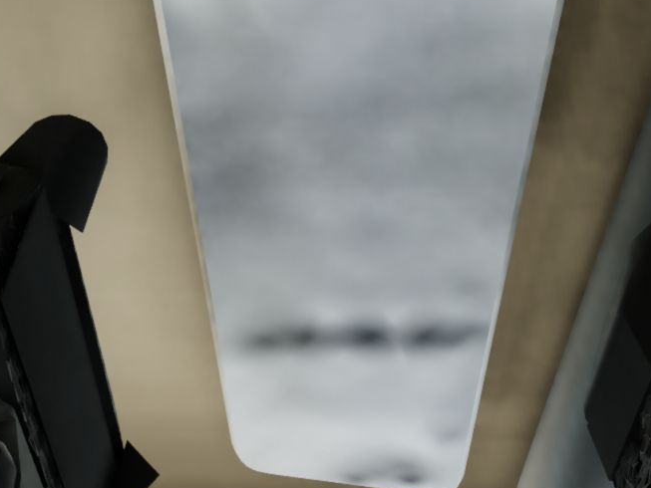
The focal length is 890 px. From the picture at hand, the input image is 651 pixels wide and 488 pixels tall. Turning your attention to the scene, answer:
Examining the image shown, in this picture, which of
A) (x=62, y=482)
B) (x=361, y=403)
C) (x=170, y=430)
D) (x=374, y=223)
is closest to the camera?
(x=62, y=482)

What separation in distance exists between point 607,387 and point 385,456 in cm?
6.2

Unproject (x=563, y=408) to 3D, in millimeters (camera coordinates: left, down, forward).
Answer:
(-45, 31, 172)

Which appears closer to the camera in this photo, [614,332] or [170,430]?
[614,332]

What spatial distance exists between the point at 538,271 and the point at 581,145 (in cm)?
2.9

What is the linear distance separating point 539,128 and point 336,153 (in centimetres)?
4.1

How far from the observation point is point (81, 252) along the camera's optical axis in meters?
0.163

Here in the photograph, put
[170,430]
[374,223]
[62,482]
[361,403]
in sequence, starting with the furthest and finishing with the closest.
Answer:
[170,430] → [361,403] → [374,223] → [62,482]

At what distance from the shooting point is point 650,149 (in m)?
0.133

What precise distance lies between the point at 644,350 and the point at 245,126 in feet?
0.182

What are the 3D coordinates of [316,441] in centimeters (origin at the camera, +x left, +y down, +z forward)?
(0.2, 3.6, 16.3)

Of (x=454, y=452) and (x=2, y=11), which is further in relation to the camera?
(x=454, y=452)

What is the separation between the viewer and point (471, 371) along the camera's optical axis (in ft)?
0.488

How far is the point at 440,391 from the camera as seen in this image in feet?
0.501

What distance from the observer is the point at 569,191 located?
15.1 centimetres

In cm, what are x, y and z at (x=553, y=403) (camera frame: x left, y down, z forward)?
(-4.5, 3.2, 17.9)

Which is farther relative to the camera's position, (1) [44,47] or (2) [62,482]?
(1) [44,47]

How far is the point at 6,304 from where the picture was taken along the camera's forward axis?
0.084 m

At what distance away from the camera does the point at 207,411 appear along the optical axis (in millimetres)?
196

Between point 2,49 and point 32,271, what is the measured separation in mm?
57

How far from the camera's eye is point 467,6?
0.339ft

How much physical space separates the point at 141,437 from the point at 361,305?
0.087 metres

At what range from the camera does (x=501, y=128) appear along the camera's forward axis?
0.377 feet
